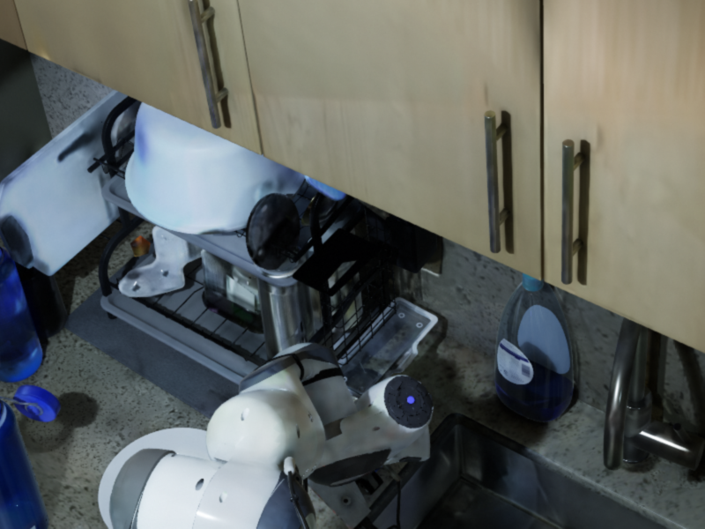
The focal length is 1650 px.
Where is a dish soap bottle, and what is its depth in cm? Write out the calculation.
Position in the image: (521, 359)
Edges: (495, 350), (571, 350)
Apparent span = 571 - 495 = 76 px
Physical span ~ 11.1 cm
Distance from the camera = focal length * physical span / apparent span = 1650 * 11.1 / 76 = 241.0 cm
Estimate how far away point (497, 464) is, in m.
2.483
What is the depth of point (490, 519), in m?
2.508
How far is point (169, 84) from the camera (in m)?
2.094
